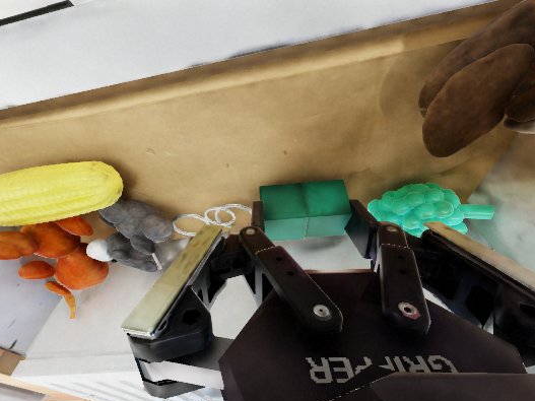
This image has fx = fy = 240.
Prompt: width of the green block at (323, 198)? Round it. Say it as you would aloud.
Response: three centimetres

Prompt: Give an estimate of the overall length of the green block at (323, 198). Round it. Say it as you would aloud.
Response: four centimetres

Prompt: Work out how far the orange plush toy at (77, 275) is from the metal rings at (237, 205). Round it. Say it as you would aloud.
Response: twelve centimetres

